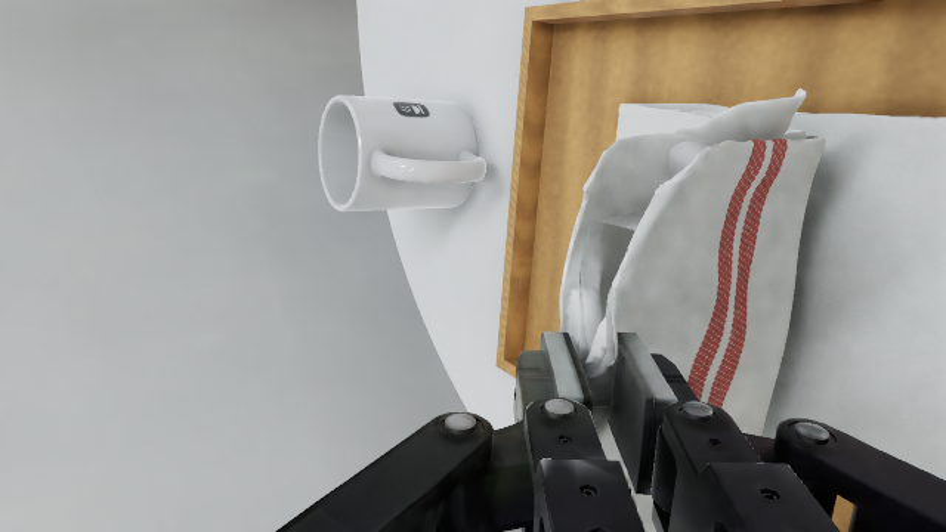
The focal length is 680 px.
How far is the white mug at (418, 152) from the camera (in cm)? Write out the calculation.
True size: about 12.3 cm
Opposite edges: (318, 152), (478, 152)
Size in pixels = 478 - 318 = 160 px
Distance from the camera = focal length * true size / size in pixels = 680 * 12.3 / 160 = 52.3 cm
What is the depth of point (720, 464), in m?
0.101
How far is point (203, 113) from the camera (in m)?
1.018
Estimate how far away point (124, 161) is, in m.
0.901
